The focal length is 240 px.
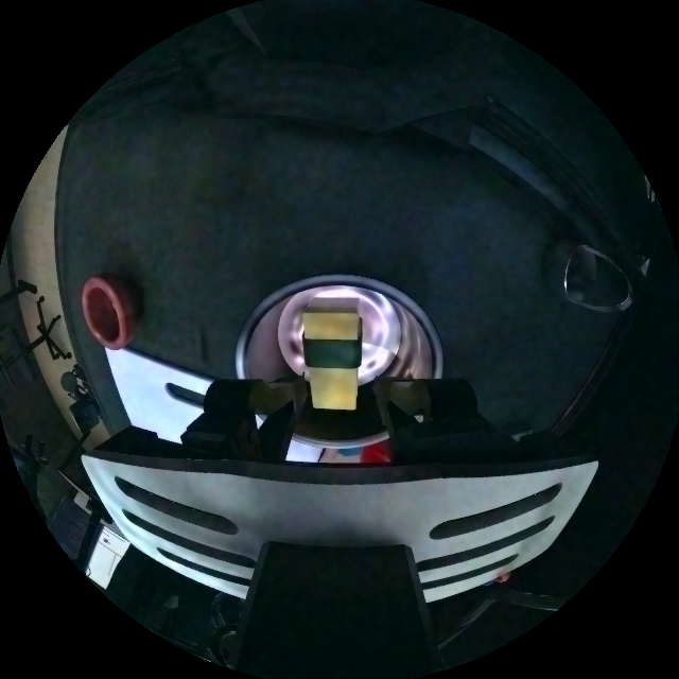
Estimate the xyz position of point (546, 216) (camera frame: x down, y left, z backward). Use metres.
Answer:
(-0.100, -0.170, -0.125)

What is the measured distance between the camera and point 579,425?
21.3 cm

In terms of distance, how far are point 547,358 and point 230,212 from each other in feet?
1.064

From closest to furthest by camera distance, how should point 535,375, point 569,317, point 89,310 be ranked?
point 89,310
point 569,317
point 535,375

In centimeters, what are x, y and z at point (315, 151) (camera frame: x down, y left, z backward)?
(-11.9, 1.5, -11.8)

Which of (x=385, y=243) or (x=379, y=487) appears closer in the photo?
(x=379, y=487)

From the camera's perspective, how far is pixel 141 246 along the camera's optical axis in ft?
0.464

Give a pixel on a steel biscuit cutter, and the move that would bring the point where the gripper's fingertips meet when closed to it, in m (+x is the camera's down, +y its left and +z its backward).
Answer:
(559, 263), offset (-0.088, -0.170, 0.031)

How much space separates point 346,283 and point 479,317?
12.9 centimetres

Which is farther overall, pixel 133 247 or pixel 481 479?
pixel 133 247

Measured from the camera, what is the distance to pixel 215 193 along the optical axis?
12.8 cm

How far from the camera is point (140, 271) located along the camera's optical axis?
0.496 feet

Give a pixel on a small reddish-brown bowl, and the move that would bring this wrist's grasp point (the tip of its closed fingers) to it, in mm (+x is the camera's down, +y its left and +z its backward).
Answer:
(119, 315), offset (-48, 172, 23)

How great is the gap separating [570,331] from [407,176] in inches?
9.24

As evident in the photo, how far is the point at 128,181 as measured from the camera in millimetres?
112

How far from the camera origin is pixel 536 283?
0.155 meters

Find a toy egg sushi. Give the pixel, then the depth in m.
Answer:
(331, 360), 0.142 m

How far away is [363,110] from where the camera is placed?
0.078 meters

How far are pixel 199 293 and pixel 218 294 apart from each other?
17mm

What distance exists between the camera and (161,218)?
0.132 metres
